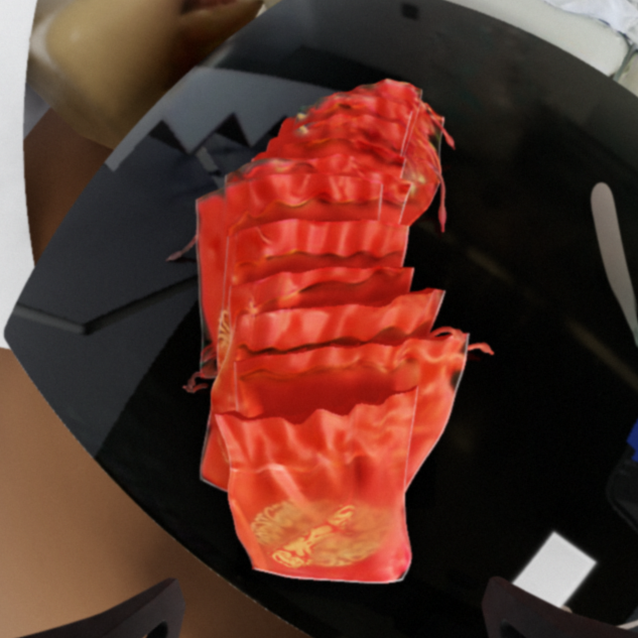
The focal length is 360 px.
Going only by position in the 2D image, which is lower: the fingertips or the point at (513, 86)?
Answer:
The fingertips.
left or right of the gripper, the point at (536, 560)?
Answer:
Right.
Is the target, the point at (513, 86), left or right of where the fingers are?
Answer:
Right.
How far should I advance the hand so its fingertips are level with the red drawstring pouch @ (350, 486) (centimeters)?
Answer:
Roughly 8.0 centimeters.
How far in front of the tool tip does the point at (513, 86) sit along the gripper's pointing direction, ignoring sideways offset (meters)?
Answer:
Roughly 0.198 meters.
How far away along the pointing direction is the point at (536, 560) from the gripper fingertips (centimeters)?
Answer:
Roughly 8.5 centimeters.
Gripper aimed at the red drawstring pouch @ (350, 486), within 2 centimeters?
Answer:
Yes.
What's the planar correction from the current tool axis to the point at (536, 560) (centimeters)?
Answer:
Right: 13.7 centimeters / down: 7.7 centimeters.
